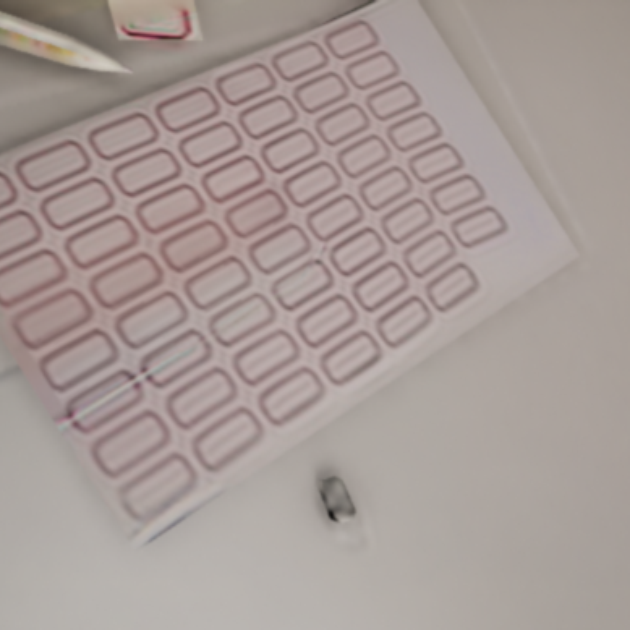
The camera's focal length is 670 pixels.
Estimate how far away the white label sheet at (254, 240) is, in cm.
22.5
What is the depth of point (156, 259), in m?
0.21
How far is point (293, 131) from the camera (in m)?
0.24
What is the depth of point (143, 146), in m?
0.22
